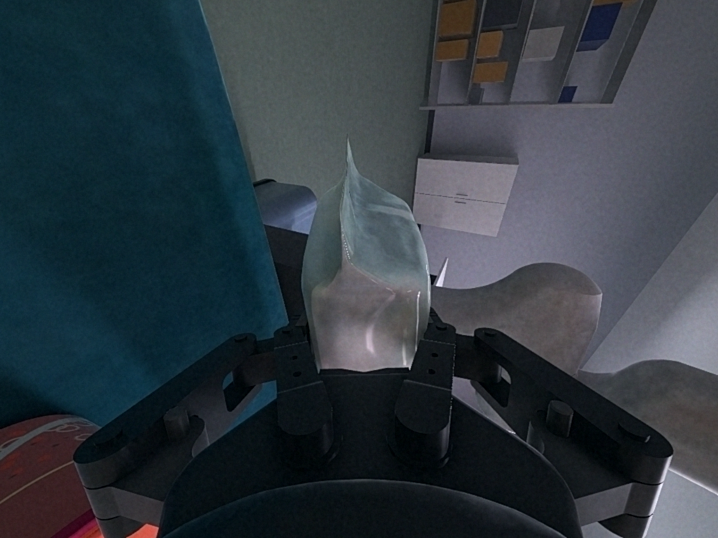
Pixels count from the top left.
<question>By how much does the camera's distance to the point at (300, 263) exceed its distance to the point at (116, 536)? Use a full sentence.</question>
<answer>The additional distance from the camera to the point at (300, 263), beyond the point at (116, 536), is 14.5 inches.</answer>
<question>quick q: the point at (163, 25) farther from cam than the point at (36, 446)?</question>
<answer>yes</answer>
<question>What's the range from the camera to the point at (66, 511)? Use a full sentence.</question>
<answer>Seen from the camera, the point at (66, 511) lies at a depth of 4.4 inches.</answer>
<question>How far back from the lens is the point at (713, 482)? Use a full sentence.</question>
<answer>The point at (713, 482) appears at a camera distance of 9.0 inches.</answer>
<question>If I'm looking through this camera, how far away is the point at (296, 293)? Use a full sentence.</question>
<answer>The depth of the point at (296, 293) is 17.3 inches.</answer>
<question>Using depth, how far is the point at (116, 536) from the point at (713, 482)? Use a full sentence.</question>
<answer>distance from the point at (116, 536) to the point at (713, 482) is roughly 17.2 inches</answer>
